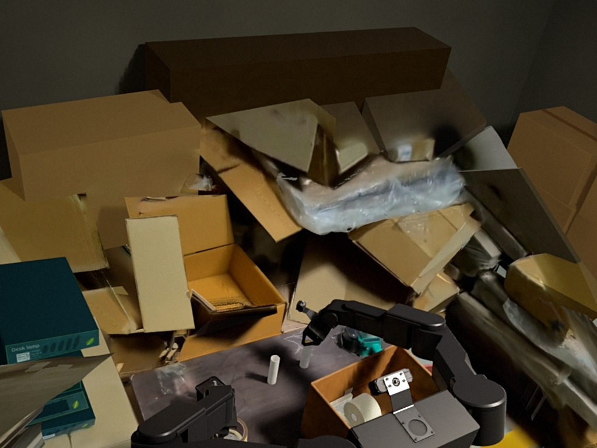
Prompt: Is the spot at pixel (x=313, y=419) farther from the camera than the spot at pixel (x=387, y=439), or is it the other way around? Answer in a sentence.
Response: Of the two, the spot at pixel (x=313, y=419) and the spot at pixel (x=387, y=439), the farther is the spot at pixel (x=313, y=419).

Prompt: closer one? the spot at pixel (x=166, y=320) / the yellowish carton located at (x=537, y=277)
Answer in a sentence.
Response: Checking the spot at pixel (x=166, y=320) against the yellowish carton located at (x=537, y=277), the one with less depth is the spot at pixel (x=166, y=320).

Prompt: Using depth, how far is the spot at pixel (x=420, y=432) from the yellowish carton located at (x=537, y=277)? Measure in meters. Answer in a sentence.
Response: The yellowish carton located at (x=537, y=277) lies at a distance from the spot at pixel (x=420, y=432) of about 1.59 m.

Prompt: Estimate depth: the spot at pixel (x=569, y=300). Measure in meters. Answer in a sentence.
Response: The camera is separated from the spot at pixel (x=569, y=300) by 2.49 m.

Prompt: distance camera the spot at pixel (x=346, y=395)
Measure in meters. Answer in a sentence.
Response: The distance from the camera to the spot at pixel (x=346, y=395) is 1.90 m.

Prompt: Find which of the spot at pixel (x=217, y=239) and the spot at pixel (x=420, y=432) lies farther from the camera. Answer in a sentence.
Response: Of the spot at pixel (x=217, y=239) and the spot at pixel (x=420, y=432), the more remote from the camera is the spot at pixel (x=217, y=239).

